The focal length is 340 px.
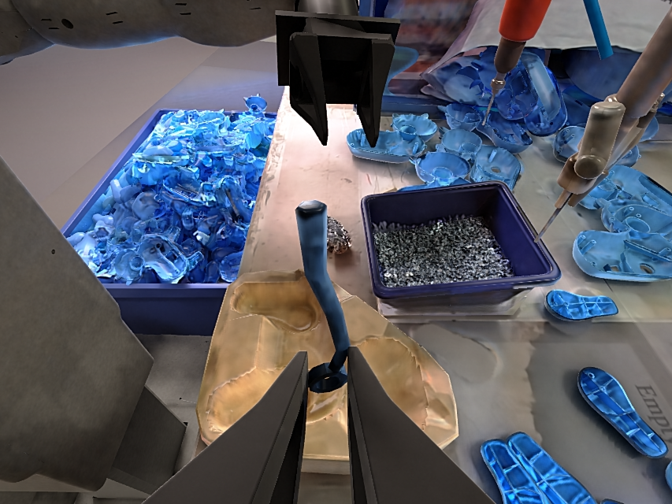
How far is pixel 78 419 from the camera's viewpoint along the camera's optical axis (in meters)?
0.36

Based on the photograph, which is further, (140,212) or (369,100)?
(140,212)

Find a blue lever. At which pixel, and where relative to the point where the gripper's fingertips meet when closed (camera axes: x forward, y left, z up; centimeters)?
(314,221), offset (-4.2, 0.2, 4.3)

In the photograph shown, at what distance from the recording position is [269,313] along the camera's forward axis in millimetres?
323

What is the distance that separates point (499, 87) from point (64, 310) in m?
0.47

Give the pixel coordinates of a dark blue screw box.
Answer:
(441, 200)

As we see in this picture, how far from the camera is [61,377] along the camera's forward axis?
0.33m

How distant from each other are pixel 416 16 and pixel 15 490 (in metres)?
1.17

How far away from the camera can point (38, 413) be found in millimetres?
308

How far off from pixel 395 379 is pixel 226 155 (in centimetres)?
69.6

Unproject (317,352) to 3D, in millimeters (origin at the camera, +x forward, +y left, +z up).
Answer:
(286, 15, -85)

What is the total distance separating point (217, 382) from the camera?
0.25 meters

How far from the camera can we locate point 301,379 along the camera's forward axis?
0.09 metres

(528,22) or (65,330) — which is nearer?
(528,22)

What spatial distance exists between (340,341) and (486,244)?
12.34 inches

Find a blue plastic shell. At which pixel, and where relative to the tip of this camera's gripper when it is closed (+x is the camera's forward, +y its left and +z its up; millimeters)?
[600,257], offset (288, -326, 30)

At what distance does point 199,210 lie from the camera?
0.76 m

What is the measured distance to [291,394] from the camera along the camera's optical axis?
0.08 metres

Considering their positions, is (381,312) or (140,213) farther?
(140,213)

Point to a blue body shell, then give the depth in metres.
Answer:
(410, 131), 0.565 metres

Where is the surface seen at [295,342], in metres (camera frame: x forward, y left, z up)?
(0.292, 0.035, -0.078)
